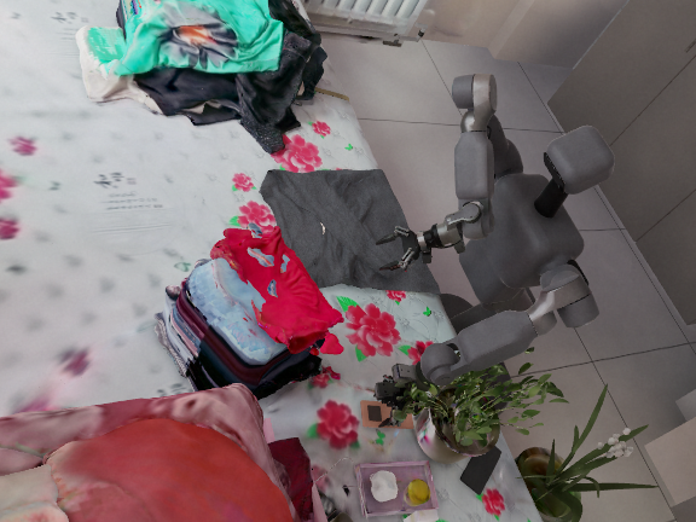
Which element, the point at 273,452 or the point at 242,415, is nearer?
the point at 242,415

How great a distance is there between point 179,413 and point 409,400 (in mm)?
769

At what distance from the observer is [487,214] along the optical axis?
1929 mm

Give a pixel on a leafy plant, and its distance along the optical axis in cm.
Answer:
[464,423], 164.5 cm

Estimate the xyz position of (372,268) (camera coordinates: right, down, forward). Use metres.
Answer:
(0.079, 0.025, 2.263)

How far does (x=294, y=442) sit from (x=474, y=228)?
0.744 meters

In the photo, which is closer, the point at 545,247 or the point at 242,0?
the point at 545,247

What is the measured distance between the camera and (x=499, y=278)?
7.076ft

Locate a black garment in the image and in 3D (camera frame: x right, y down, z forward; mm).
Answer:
[264,112], at (-287, -508, 2465)

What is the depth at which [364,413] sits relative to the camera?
6.389 ft

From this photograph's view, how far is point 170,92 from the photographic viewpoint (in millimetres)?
2334

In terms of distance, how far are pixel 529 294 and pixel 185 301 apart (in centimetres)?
148.8

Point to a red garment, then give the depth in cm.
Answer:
(307, 317), 166.3 cm

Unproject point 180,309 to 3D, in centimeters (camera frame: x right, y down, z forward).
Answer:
(-39.0, 11.5, 169.4)

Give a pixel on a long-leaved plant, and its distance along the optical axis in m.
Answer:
(544, 482), 2.313 m

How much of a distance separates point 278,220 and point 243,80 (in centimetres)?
52.0

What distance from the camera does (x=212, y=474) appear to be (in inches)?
38.28

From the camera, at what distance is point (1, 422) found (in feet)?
3.410

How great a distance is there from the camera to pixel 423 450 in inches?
76.78

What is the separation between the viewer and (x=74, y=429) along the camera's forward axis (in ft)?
3.482

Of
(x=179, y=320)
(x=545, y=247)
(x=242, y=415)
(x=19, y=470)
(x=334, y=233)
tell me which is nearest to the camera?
(x=19, y=470)
